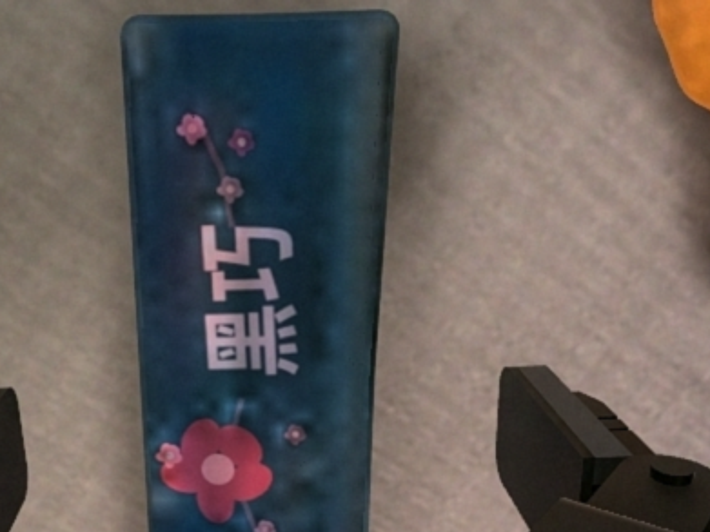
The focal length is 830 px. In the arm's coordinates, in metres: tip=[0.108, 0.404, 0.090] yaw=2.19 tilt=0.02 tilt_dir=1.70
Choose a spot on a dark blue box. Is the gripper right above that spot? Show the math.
Dark blue box: pixel (282, 349)
Where the gripper would land: (254, 350)
Error right in the picture ≈ 0.007 m
Error up in the picture ≈ -0.001 m
Picture right, in the arm's axes = (cos(yaw), sin(yaw)) = (cos(2.19), sin(2.19)) = (-0.580, 0.814)
Picture up, in the arm's axes = (-sin(yaw), cos(yaw)) = (-0.814, -0.580)
Move = error right * picture right + error up * picture up = 0.007 * (-0.580, 0.814) + (-0.001) * (-0.814, -0.580) = (-0.003, 0.006) m
Goal = tip + move = (0.108, 0.404) + (-0.003, 0.006) = (0.105, 0.410) m
Distance to move = sqrt((-0.003)^2 + 0.006^2) = 0.007 m
Lined up (within 0.02 m)? 0.007 < 0.02, so yes
